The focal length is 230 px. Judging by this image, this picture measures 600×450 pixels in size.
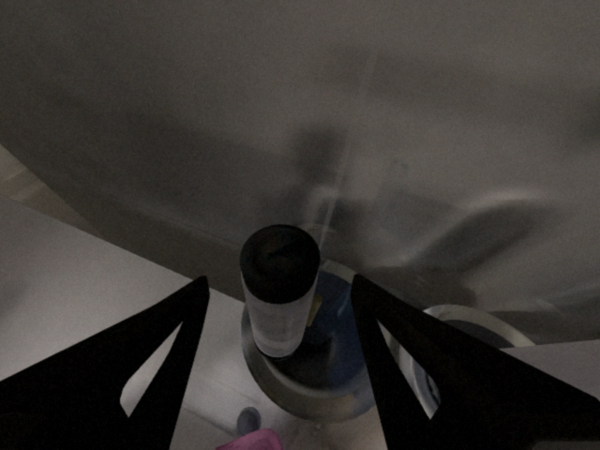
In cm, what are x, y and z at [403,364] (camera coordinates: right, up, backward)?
(8.4, -12.0, -19.3)

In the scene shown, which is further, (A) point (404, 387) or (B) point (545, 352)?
(B) point (545, 352)

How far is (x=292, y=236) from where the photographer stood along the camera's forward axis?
107mm

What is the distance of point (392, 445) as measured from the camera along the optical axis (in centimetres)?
7.8

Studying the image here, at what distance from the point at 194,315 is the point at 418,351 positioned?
0.288 feet

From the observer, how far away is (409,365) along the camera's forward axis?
19.7 cm

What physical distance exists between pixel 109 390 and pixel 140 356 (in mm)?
11

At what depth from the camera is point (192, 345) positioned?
0.09m

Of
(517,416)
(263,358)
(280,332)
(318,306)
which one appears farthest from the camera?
(263,358)

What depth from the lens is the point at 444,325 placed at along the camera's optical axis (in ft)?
0.22

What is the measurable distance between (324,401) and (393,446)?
0.12 metres

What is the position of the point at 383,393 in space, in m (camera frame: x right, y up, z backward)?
(0.030, -0.063, -0.084)

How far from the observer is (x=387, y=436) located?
8.1cm

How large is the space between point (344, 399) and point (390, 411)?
118mm

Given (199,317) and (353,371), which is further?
(353,371)

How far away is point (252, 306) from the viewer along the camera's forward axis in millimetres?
107

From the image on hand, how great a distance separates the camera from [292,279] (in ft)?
0.29

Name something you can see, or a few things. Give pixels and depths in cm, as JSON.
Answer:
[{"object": "white thread cone", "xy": [277, 327], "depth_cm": 11.8}]
